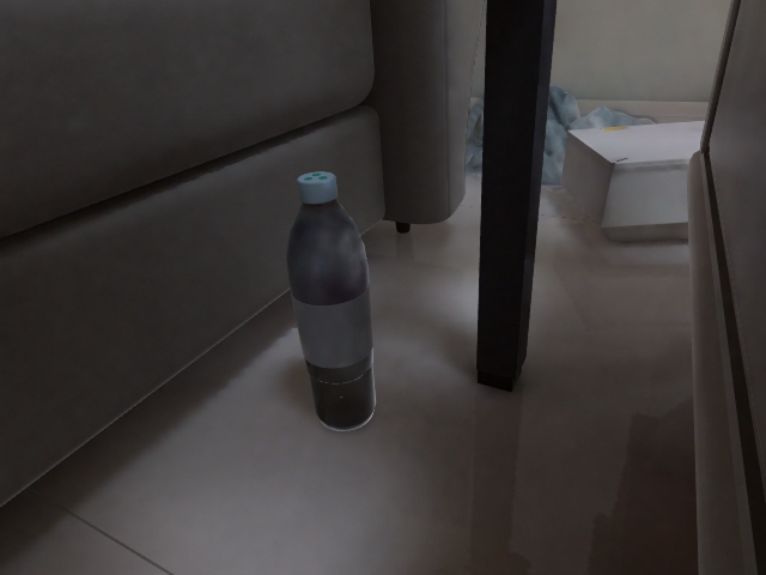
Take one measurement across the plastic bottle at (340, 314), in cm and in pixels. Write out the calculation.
Physical span: about 6.6 cm
Endpoints: (295, 320), (370, 311)
Span in the image = sqrt((370 - 295)^2 + (320 - 311)^2) = 76 px
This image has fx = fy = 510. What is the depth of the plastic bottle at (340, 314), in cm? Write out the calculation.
Depth = focal length * physical span / span in the image = 510 * 6.6 / 76 = 44.3 cm
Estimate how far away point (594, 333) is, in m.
0.62
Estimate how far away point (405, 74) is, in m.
0.66
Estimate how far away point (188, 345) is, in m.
0.47
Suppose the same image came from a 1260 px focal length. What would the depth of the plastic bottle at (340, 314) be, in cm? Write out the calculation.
Depth = focal length * physical span / span in the image = 1260 * 6.6 / 76 = 109.4 cm
